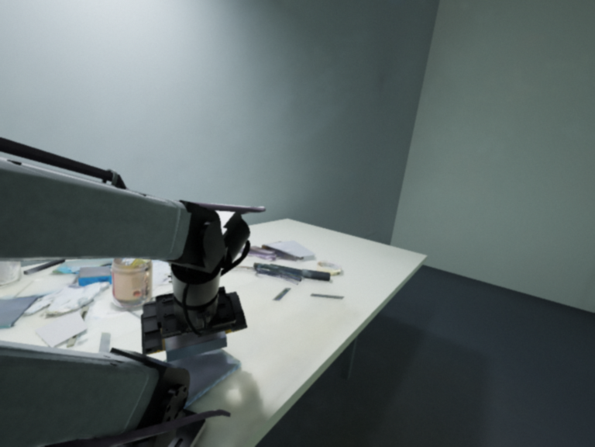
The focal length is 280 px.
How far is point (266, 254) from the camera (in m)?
1.033
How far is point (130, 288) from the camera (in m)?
0.622
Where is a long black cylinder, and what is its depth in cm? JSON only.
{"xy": [317, 275], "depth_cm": 88.1}
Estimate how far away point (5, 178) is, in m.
0.133
